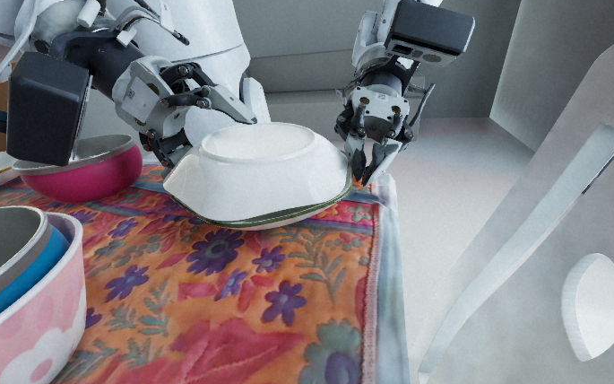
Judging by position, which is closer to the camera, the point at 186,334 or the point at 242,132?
the point at 186,334

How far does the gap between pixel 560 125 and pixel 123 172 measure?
0.454 m

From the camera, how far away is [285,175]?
8.16 inches

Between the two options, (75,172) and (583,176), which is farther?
(75,172)

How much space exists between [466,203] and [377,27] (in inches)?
57.72

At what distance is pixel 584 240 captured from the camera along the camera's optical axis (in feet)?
0.438

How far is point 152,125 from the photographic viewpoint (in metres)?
0.257

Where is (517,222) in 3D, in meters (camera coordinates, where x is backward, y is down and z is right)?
(-0.183, 0.024, 0.171)

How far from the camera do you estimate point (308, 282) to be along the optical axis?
0.182 m

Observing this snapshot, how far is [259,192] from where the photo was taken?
199 millimetres

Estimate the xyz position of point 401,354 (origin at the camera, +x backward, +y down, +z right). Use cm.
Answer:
(-13.7, 9.4, 5.5)

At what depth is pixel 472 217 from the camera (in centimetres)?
132.7

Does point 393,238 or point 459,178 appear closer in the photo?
point 393,238

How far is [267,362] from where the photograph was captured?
0.460 ft

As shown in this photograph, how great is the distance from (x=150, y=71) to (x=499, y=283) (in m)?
1.308

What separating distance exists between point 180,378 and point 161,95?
22.8cm

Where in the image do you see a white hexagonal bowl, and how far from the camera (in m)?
[268,177], 0.204 m

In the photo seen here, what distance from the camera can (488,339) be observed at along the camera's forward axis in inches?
7.46
